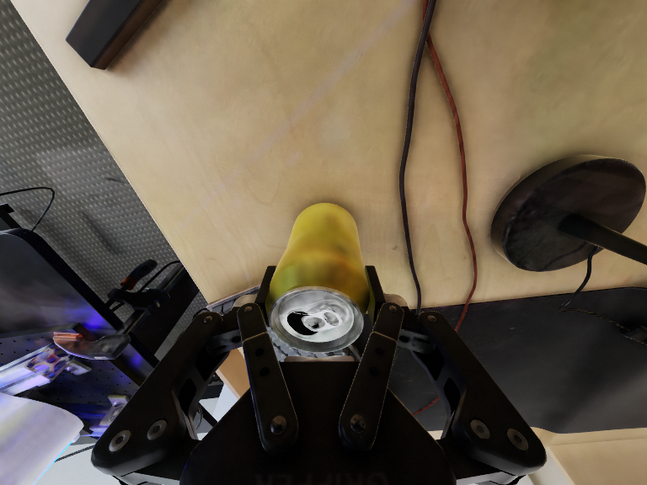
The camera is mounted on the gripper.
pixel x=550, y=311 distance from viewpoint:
0.293 m
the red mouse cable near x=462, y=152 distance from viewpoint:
0.190 m
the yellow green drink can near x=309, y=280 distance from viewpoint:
0.115 m
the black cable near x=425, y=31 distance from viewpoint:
0.149 m
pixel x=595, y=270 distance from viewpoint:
0.263 m
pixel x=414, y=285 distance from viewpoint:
0.274 m
